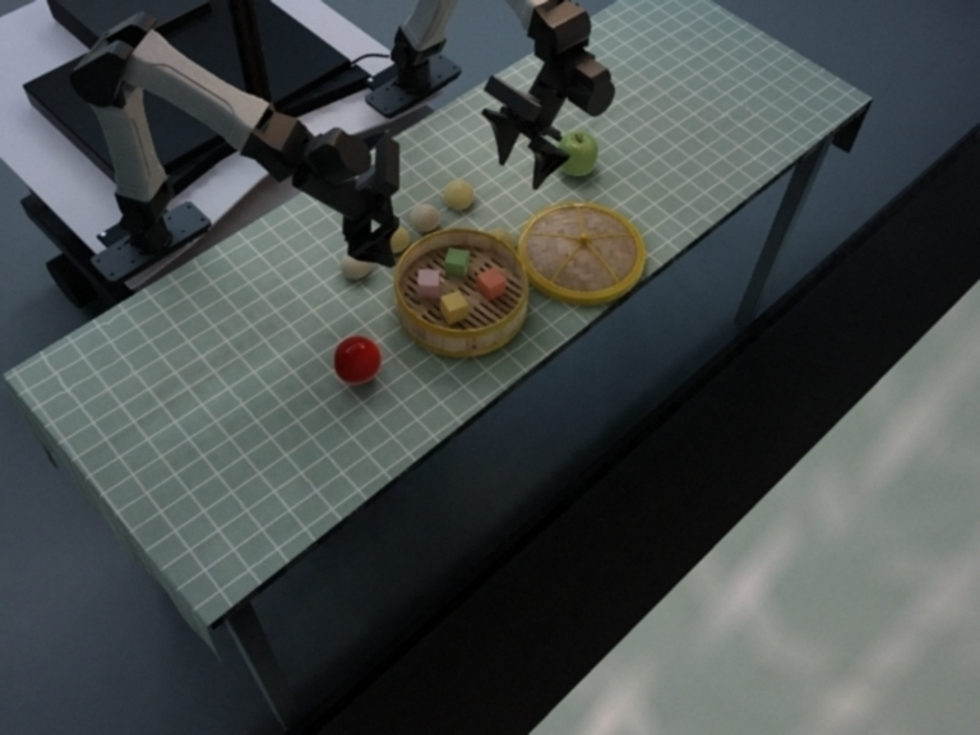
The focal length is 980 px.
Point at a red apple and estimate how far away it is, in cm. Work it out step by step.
Location: (360, 364)
Opposite edges: (357, 335), (357, 384)
Size in pixels = 384 - 335 = 49 px
True size: about 7.4 cm
Depth = focal length * true size / size in pixels = 980 * 7.4 / 49 = 148.0 cm
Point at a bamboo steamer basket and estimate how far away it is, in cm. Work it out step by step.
Location: (512, 263)
Opposite edges: (394, 292), (527, 292)
Size in pixels = 527 - 394 = 133 px
True size: about 21.3 cm
Depth = focal length * true size / size in pixels = 980 * 21.3 / 133 = 156.9 cm
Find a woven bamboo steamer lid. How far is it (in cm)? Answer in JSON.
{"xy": [587, 245], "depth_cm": 167.5}
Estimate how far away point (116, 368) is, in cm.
154.8
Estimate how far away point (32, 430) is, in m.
1.63
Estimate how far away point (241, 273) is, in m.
1.66
